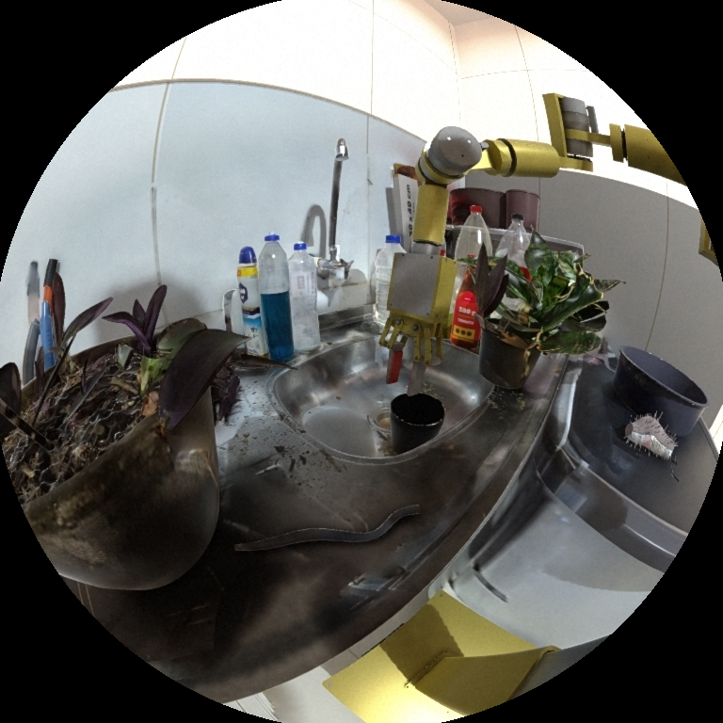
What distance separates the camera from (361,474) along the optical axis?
258mm

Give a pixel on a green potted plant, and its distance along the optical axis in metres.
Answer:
[529,329], 0.345 metres

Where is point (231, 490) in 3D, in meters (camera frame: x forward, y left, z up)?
(0.223, 0.139, -0.137)

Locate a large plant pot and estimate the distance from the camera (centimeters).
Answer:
(160, 488), 9.2 centimeters

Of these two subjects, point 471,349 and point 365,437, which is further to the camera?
point 471,349

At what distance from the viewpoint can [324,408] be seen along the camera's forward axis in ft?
1.771

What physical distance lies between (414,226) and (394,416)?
0.283 meters

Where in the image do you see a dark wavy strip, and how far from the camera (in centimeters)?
(283, 540), 17.3 centimeters

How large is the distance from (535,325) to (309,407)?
0.469 m

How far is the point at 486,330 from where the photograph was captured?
16.20 inches

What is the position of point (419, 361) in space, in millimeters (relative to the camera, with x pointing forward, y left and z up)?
(368, -85, -1)

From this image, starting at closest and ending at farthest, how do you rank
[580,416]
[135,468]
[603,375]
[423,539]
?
[135,468], [423,539], [580,416], [603,375]

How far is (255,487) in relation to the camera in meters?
0.232

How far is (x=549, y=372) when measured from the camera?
47.2cm

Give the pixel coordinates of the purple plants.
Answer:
[183, 383]

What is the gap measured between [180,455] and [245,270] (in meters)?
0.363

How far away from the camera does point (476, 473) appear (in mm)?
253

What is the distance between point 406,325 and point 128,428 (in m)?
0.359

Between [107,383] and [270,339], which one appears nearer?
[107,383]

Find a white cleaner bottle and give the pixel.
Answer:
(249, 313)

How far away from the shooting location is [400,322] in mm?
380

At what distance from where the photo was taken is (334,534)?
18.4 cm
